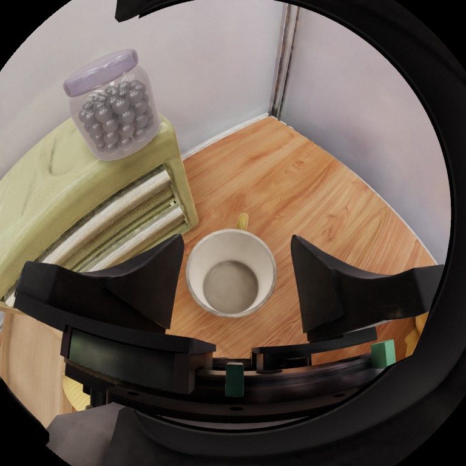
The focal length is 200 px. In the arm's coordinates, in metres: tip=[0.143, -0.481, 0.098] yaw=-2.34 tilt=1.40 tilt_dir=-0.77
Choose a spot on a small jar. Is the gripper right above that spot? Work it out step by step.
Small jar: at (105, 127)
Going straight down, the gripper lands at: (234, 271)
Gap right in the picture ~ -0.079 m
Gap up in the picture ~ 0.029 m
Picture right, in the arm's axes = (cos(yaw), sin(yaw)) = (cos(-2.34), sin(-2.34)) = (-0.696, -0.718)
Picture up, in the arm's axes = (-sin(yaw), cos(yaw)) = (0.718, -0.696)
Move = gap right * picture right + gap up * picture up = -0.079 * (-0.696, -0.718) + 0.029 * (0.718, -0.696) = (0.076, 0.037) m
Target = tip + move = (0.143, -0.481) + (0.076, 0.037) = (0.219, -0.444) m
Length of the move = sqrt(0.076**2 + 0.037**2) = 0.085 m
Lined up (within 0.02 m)? 0.085 >= 0.02, so no
